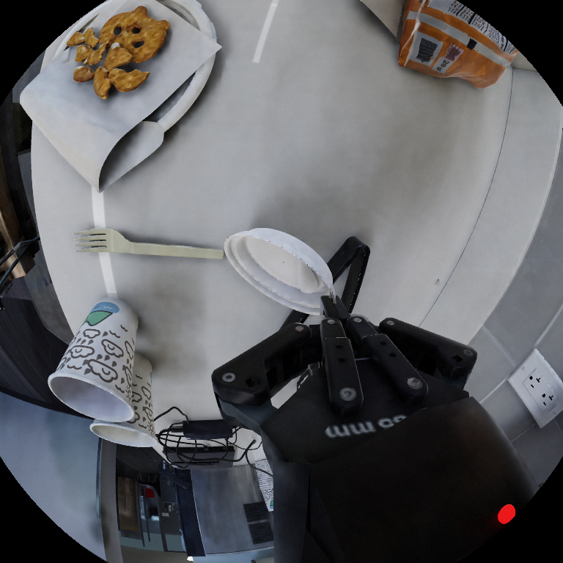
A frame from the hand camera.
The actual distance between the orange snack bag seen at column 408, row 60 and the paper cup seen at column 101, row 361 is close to 39cm.
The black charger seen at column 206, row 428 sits 40cm from the camera.
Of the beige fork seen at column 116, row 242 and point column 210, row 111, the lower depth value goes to point column 210, row 111.
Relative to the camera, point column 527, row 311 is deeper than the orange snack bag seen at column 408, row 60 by 8cm.
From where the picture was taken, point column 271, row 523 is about 57cm away.
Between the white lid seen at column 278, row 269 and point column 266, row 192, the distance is 7cm.
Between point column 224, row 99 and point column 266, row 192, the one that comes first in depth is point column 224, row 99.
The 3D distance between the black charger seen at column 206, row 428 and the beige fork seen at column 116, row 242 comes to 42cm.
